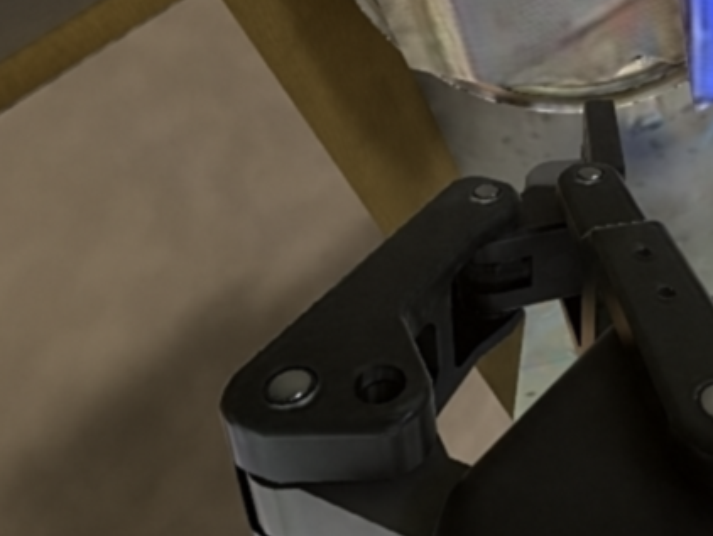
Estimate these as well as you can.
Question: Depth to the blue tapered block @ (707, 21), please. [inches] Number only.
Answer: 7.2

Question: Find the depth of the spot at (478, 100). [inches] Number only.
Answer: 13.3

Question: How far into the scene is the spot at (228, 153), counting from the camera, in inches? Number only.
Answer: 6.9

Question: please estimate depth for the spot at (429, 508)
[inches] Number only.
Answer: 3.2

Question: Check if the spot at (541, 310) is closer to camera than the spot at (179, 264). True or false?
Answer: False.

